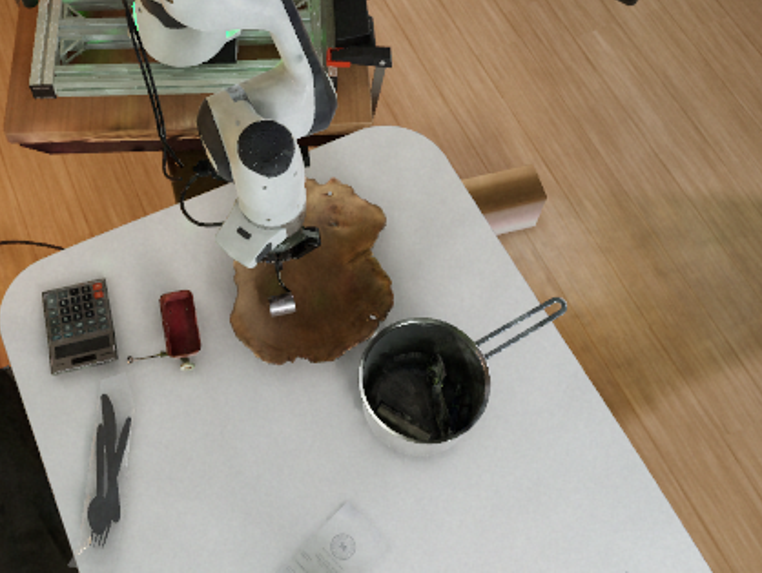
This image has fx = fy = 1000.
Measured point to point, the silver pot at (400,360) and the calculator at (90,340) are 46 cm apart.
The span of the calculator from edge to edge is 10 cm.
